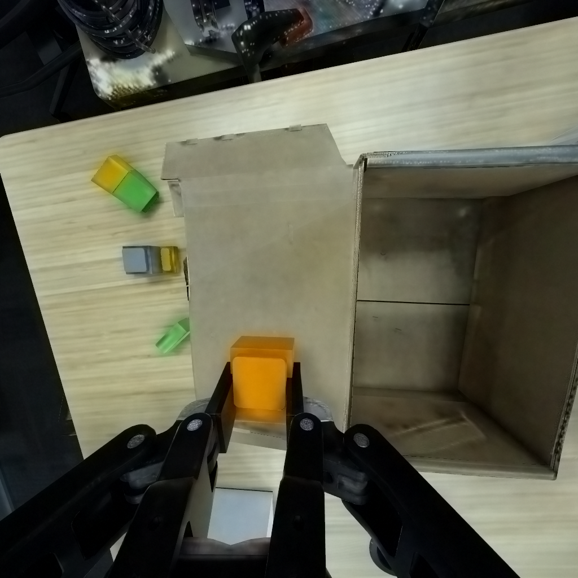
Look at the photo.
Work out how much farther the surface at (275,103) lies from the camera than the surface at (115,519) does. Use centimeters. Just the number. 16.5
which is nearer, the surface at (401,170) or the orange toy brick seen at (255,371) orange toy brick seen at (255,371)
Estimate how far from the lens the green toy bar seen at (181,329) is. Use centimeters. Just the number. 25.8
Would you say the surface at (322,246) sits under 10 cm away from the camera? Nope.
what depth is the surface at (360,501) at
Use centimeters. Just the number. 7.2
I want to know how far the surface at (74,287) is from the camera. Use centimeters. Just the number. 28.4
